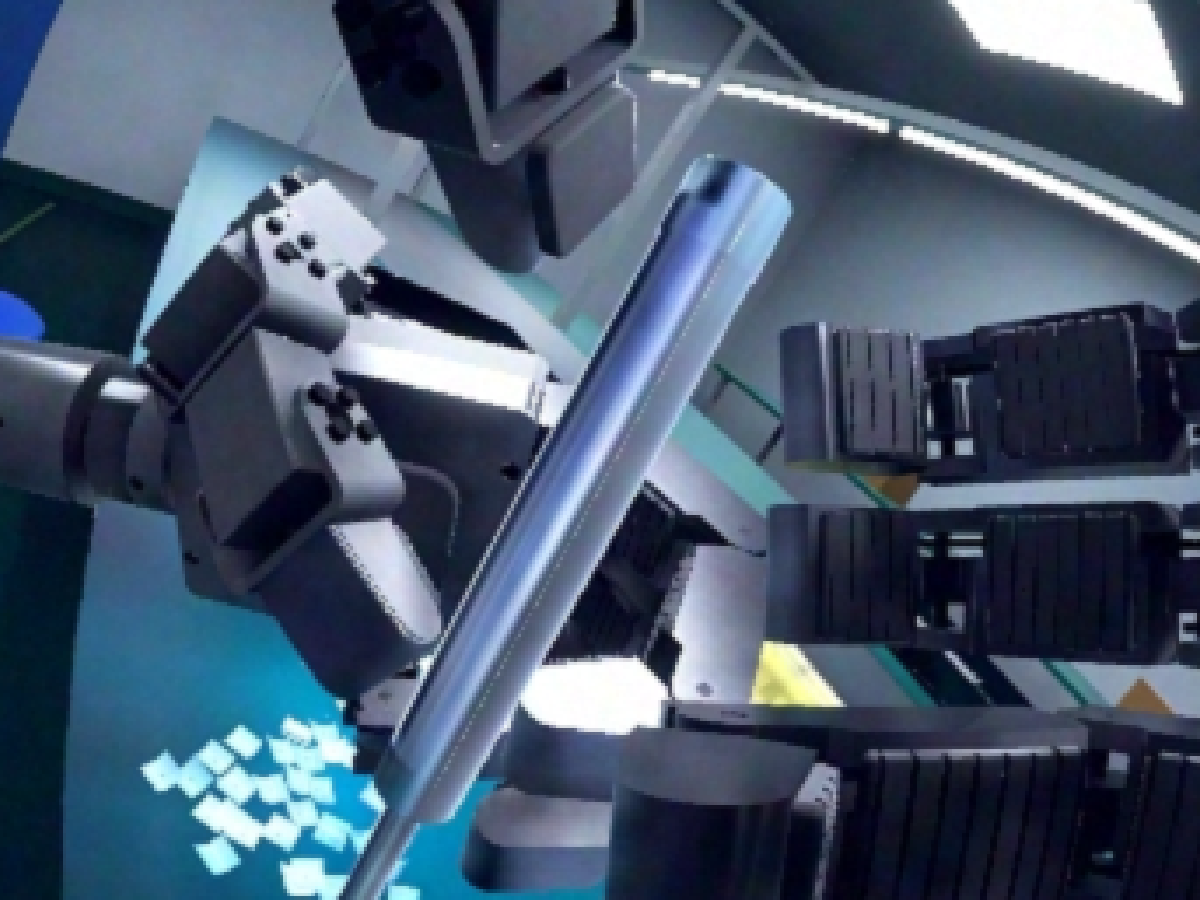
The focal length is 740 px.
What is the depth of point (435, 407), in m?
0.177
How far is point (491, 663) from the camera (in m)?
0.110
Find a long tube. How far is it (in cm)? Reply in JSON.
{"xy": [638, 414], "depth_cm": 10.1}
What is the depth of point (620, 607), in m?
0.189
